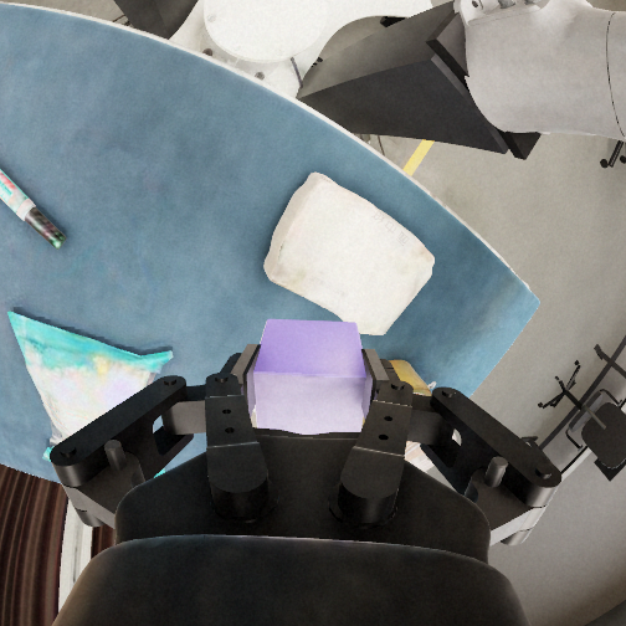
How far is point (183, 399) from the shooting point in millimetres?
104

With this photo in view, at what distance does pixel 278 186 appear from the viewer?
0.241 metres

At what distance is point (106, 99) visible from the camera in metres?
0.162

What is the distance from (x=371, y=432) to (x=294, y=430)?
8.0 cm

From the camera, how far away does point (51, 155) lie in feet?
0.546

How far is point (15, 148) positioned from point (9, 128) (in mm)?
19

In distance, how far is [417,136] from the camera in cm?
41.5

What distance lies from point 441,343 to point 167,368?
0.337 meters

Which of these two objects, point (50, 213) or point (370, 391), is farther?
point (50, 213)

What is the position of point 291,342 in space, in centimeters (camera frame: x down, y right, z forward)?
(1.4, -1.1, 15.5)

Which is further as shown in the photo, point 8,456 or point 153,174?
point 8,456

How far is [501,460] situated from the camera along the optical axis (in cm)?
6.8

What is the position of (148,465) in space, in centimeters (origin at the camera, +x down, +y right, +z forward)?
(4.9, -5.3, 8.5)

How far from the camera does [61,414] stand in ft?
0.818

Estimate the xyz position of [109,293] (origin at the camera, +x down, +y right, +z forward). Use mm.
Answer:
(-17, -178, 241)

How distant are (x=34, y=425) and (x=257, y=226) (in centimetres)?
37.9

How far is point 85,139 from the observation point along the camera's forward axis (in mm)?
172

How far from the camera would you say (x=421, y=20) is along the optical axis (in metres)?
0.263

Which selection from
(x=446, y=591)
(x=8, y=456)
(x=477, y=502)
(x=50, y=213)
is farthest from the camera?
(x=8, y=456)

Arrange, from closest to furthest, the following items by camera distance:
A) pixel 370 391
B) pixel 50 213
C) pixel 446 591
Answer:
pixel 446 591
pixel 370 391
pixel 50 213

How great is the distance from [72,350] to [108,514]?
25.3 cm

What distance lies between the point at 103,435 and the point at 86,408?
0.825 ft

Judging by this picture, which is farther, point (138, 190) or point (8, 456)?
point (8, 456)
